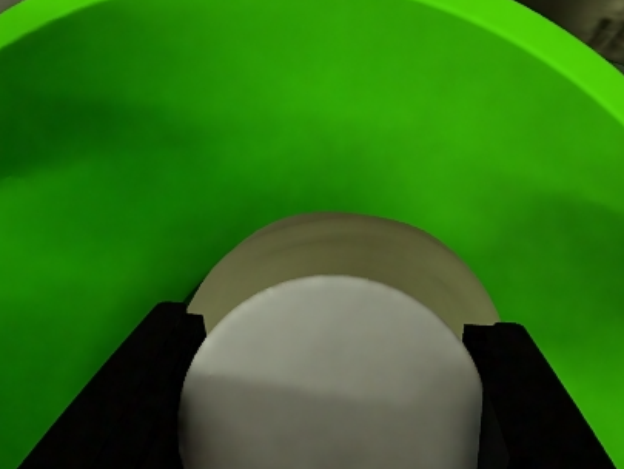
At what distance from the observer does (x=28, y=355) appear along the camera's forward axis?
0.833 feet

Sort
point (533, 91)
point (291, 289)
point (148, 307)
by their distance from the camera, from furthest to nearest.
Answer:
point (148, 307) > point (533, 91) > point (291, 289)

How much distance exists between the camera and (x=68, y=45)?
0.464 ft

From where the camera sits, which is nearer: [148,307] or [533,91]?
[533,91]

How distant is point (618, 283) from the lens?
165 millimetres

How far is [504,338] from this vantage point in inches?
2.44

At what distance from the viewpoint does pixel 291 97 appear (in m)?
0.196

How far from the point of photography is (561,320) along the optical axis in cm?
22.0

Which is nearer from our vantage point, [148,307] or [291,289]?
[291,289]

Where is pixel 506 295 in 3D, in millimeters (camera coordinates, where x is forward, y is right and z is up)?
(269, 92, -28)

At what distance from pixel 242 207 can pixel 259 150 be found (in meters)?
0.086

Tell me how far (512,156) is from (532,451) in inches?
5.58

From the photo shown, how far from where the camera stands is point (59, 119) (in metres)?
0.171

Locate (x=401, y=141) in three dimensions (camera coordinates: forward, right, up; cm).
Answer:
(20.9, 3.2, 3.4)

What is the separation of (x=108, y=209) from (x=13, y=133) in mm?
87

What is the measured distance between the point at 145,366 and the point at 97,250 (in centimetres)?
23.3

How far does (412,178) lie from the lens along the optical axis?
0.240 m

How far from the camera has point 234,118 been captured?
21.2 centimetres

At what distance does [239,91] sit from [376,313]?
150mm

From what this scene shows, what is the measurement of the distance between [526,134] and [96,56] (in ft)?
0.392

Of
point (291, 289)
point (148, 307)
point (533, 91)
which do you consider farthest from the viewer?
point (148, 307)

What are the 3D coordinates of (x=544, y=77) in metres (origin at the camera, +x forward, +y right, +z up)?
(0.128, 0.053, 0.037)
